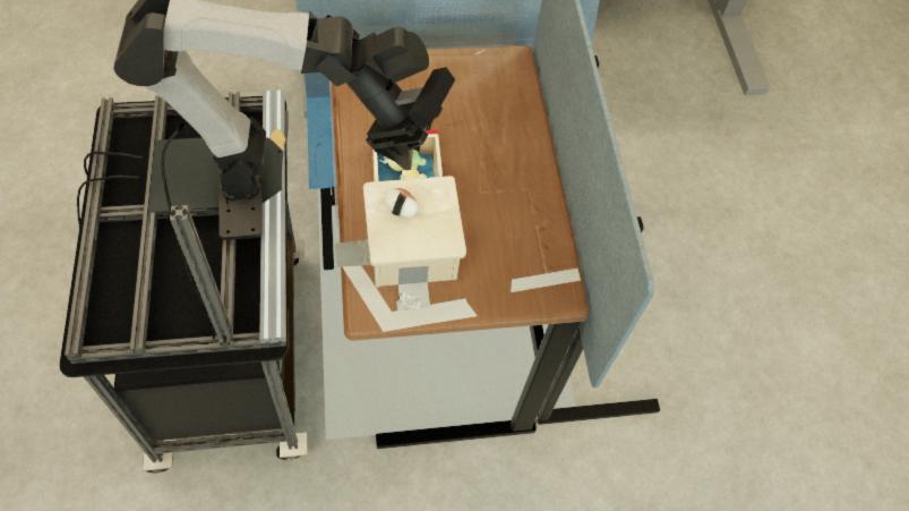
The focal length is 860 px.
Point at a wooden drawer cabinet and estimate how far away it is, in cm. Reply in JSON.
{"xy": [437, 236], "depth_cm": 136.1}
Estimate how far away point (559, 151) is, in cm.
158.6
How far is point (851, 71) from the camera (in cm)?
266.6
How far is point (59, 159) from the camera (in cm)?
227.7
